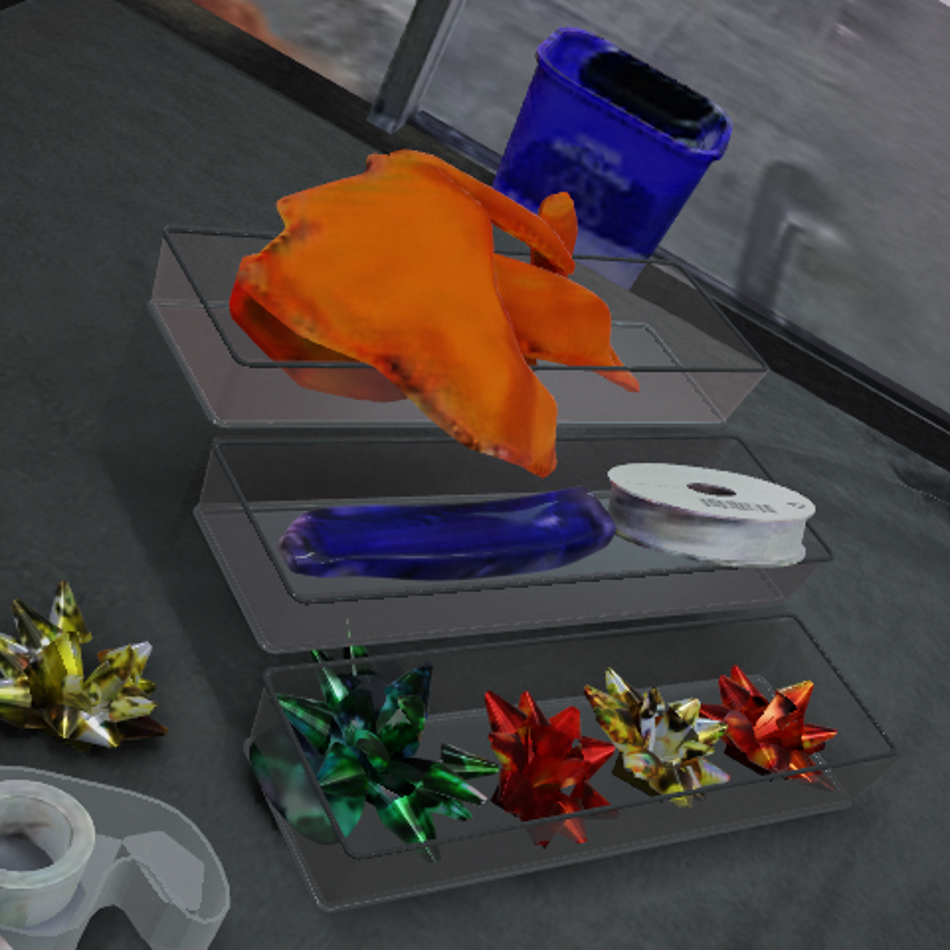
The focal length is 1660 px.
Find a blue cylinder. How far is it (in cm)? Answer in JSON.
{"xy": [343, 541], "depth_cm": 58.1}
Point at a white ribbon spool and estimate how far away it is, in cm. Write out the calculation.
Pixel: (741, 509)
Edges: (609, 496), (803, 534)
Span in the image = sqrt((803 - 609)^2 + (534 - 496)^2) = 198 px
Actual span ≈ 7.7 cm
Depth = focal length * actual span / span in the image = 1660 * 7.7 / 198 = 64.6 cm
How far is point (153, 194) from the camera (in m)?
0.805
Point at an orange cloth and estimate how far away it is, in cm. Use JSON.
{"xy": [351, 282], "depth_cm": 57.9}
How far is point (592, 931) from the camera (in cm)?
56.3
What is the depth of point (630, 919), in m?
0.575
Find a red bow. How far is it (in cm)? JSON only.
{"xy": [549, 762], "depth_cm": 59.0}
